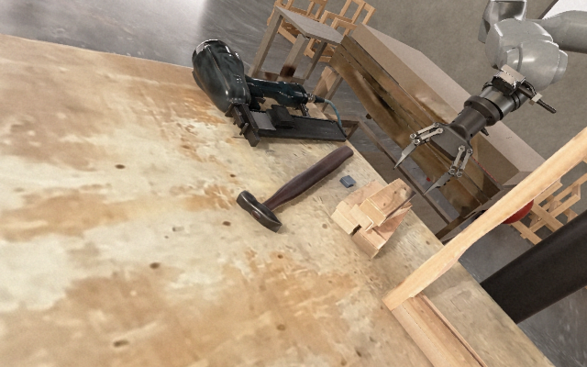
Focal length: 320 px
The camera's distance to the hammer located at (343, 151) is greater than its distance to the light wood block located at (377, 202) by 9.8 inches.
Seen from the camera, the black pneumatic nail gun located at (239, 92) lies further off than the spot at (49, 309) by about 14.2 inches.
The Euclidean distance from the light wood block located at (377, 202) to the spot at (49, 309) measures 17.6 inches.
